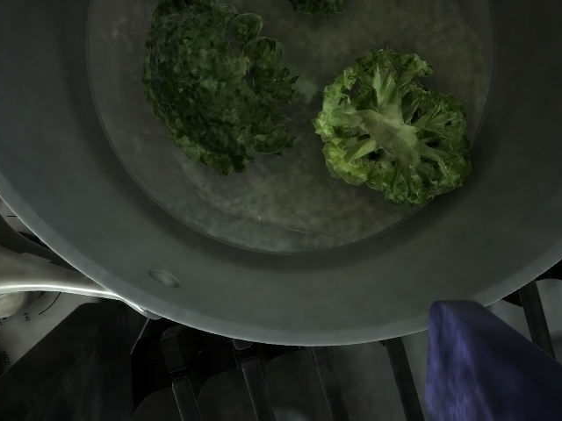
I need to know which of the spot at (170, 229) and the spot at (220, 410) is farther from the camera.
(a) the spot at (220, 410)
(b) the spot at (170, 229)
a
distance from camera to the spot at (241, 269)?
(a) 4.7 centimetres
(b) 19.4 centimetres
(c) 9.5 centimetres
b
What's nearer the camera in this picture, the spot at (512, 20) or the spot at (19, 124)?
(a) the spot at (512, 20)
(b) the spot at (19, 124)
b
